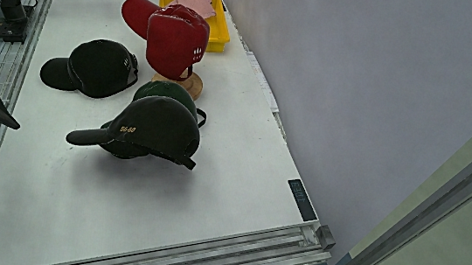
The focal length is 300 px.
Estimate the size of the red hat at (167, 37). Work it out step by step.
Physical size ≈ 24.2 cm
Edges: (122, 15), (203, 55)
Apparent size = √((203 - 122)² + (55 - 15)²) = 90 px
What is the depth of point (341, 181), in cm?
62.2
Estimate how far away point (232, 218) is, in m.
0.666
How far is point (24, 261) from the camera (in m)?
0.552
